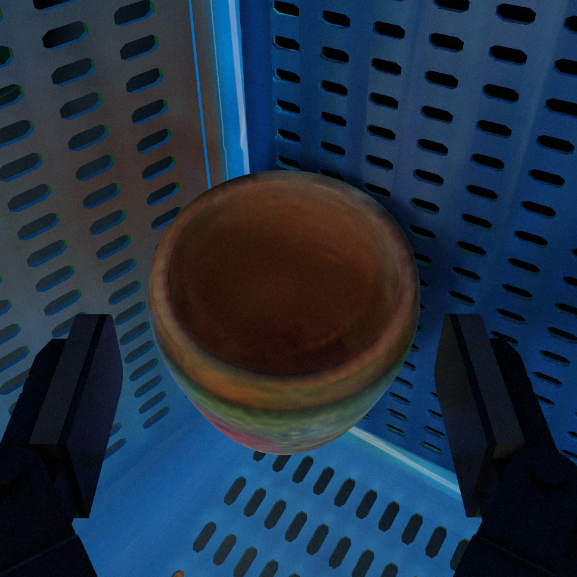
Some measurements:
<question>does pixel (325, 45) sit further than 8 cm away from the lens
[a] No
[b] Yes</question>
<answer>[b]</answer>
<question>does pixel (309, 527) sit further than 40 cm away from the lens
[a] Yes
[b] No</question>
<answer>[b]</answer>
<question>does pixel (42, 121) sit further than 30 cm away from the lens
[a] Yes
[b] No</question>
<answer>[b]</answer>
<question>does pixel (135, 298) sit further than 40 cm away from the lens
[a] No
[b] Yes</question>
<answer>[a]</answer>
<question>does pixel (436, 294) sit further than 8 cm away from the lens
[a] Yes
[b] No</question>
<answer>[a]</answer>
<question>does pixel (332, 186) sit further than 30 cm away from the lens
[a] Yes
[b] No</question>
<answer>[b]</answer>
